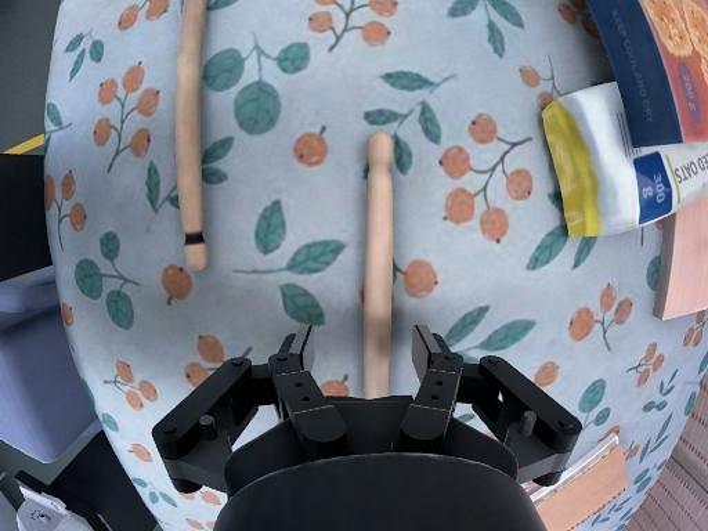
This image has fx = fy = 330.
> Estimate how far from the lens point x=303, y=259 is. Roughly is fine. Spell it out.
eight inches
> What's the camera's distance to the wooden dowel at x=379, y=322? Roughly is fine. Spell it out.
eight inches
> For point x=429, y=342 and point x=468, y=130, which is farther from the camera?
point x=468, y=130
